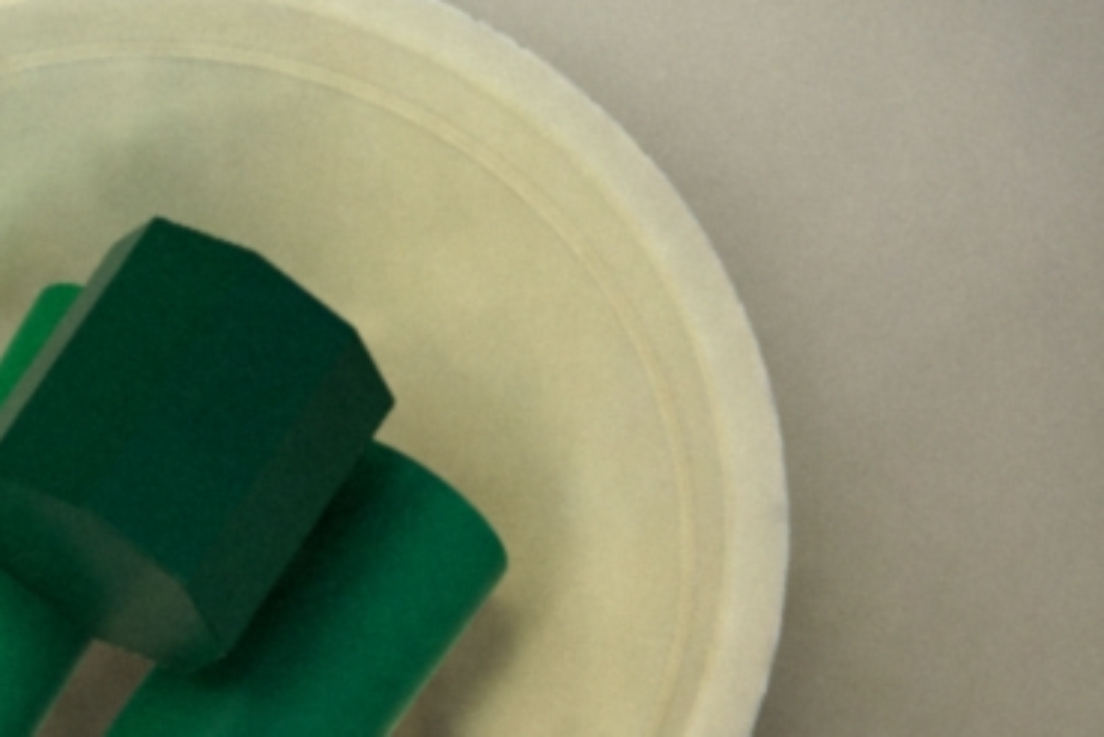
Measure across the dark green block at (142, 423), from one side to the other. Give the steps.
Physical size ≈ 4.0 cm
Edge pixels: (39, 352), (305, 536)
Size in the image = √((305 - 39)² + (536 - 352)²) = 323 px
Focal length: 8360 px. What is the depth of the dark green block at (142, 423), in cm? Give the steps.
Distance = focal length × physical size / size in the image = 8360 × 4.0 / 323 = 103.5 cm
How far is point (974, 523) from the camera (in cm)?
107.0
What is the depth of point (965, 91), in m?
1.09
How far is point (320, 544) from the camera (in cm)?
104.0
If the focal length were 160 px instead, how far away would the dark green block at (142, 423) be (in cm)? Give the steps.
Distance = focal length × physical size / size in the image = 160 × 4.0 / 323 = 2.0 cm
